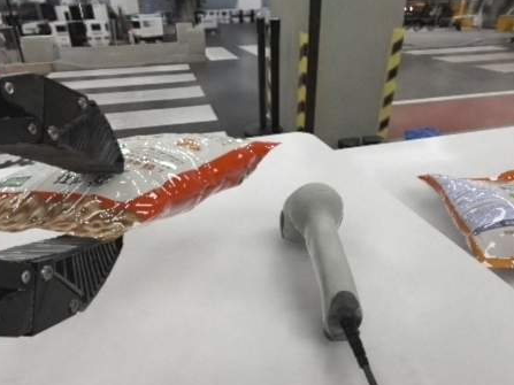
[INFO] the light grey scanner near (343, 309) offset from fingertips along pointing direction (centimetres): 9.6
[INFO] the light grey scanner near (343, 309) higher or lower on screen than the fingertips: lower
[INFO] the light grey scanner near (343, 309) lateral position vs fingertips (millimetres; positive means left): -148
